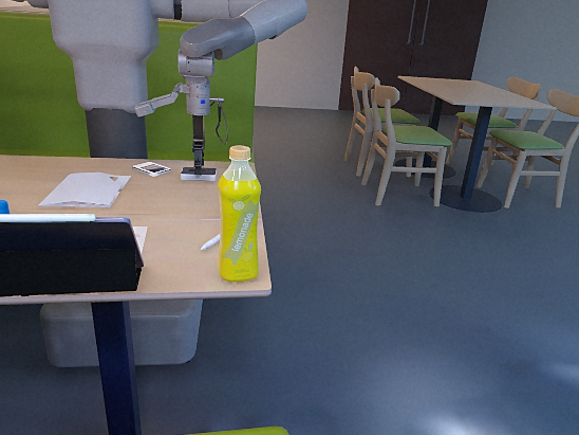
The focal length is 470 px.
Input: Who is nearer to the camera, the yellow drink bottle near (239, 250) or the white paper sheets near (78, 186)?
Output: The yellow drink bottle
Input: Need the yellow drink bottle near (239, 250)'s length.
Output: 20.5 centimetres
Input: What's the yellow drink bottle near (239, 250)'s width?
Output: 5.9 centimetres
Input: Judging from the image, how far is the white paper sheets near (78, 186) from the black tablet near (6, 246)?
Output: 43.7 centimetres
Input: Camera-to-stylus range?
Output: 62.7 centimetres
